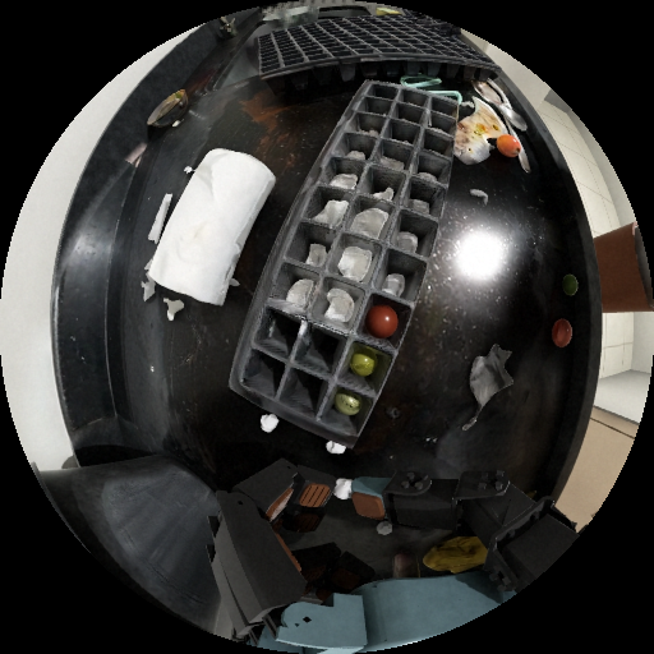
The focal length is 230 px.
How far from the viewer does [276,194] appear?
0.167m

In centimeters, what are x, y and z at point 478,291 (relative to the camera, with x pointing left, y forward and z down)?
(-11.5, 14.3, -2.7)

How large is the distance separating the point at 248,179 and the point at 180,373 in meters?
0.180

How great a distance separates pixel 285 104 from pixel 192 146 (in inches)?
5.04

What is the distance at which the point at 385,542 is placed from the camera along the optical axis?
0.155 meters

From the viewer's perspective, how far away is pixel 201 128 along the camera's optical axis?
0.603 ft

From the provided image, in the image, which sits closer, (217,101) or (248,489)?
(248,489)

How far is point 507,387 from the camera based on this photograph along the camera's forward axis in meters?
0.139

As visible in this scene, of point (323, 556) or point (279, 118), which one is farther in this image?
point (279, 118)

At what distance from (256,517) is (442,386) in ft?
0.478

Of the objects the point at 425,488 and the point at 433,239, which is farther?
the point at 433,239

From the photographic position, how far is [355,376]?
0.136 m

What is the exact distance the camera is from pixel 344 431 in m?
0.121

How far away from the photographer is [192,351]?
0.181m

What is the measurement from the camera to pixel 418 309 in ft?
0.496

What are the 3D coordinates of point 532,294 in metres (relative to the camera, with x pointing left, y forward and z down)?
(-0.173, 0.134, -0.028)

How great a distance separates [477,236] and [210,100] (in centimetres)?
40.8

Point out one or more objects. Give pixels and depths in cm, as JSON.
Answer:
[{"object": "white paper roll", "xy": [189, 239], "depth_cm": 11.5}, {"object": "grey seed tray", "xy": [299, 367], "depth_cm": 12.4}, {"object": "grey paper scrap", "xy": [493, 377], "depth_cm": 13.4}, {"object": "orange-red cherry tomato", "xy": [510, 151], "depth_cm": 11.6}, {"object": "large black seed tray", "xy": [346, 73], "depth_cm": 13.4}, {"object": "torn white paper scrap", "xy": [164, 211], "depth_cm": 18.4}]
